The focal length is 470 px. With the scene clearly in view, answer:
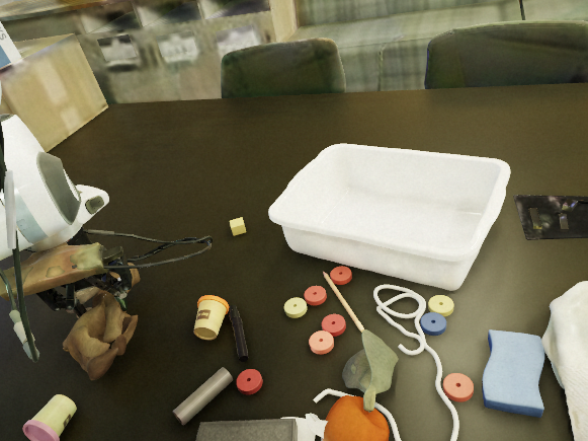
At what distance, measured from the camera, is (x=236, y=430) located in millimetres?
593

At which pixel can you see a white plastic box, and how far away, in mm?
[326,203], 983 mm

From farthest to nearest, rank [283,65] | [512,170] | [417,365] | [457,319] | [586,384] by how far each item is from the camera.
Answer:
[283,65]
[512,170]
[457,319]
[417,365]
[586,384]

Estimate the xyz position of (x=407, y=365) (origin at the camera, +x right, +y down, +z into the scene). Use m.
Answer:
(0.157, 0.201, 0.658)

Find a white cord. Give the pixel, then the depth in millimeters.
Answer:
(414, 295), 741 millimeters

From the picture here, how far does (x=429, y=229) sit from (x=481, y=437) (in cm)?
39.6

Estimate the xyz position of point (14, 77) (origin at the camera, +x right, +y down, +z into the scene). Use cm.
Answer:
(-85.5, -43.7, 144.0)

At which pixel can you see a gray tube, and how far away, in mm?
(200, 400), 647 mm

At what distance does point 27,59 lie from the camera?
1.483 metres

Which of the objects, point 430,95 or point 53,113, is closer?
point 430,95

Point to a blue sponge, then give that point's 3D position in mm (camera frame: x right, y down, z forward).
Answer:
[512,362], at (280, 181, 609)

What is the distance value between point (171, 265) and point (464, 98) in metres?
0.893

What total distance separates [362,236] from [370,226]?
0.588 feet

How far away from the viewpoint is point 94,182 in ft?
4.246

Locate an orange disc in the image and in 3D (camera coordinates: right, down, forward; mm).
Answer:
[324,338], at (45, 175, 708)

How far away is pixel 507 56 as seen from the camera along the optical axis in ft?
4.291

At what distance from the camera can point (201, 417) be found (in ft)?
2.131

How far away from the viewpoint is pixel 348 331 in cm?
72.5

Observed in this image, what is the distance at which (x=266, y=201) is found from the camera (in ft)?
3.481

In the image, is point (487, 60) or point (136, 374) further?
point (487, 60)

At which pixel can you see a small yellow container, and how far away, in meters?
(60, 413), 0.655 meters

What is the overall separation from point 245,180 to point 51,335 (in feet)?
1.760

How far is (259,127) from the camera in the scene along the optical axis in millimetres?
1390
